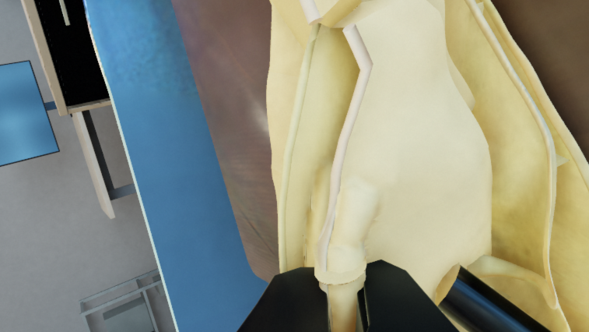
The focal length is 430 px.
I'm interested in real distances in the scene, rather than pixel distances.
est. distance the spot at pixel (x=408, y=330) to the spot at pixel (x=302, y=54) = 10.7 cm
farther target (the spot at pixel (x=522, y=77), the spot at pixel (x=257, y=263)) = the spot at pixel (x=257, y=263)
camera-to-spot at pixel (x=247, y=196) distance = 33.8 cm
the spot at pixel (x=408, y=58) depth value = 8.1 cm
Euclidean the spot at pixel (x=522, y=77)–the spot at pixel (x=247, y=196) = 25.4 cm
the spot at pixel (x=302, y=54) camera depth = 15.4 cm
